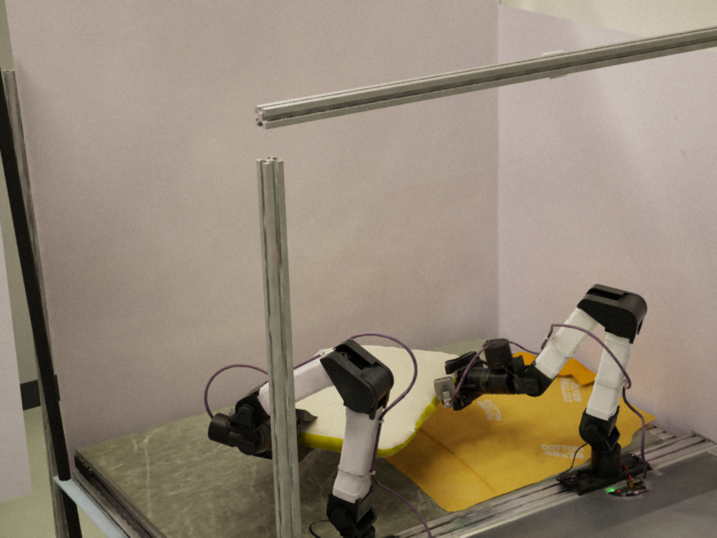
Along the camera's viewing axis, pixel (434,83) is 7.2 ft out.
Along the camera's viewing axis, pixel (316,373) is 8.6 ft out.
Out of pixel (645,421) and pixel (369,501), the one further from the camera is pixel (645,421).
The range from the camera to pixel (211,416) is 9.5 ft.
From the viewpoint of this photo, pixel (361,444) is 8.7 ft away.
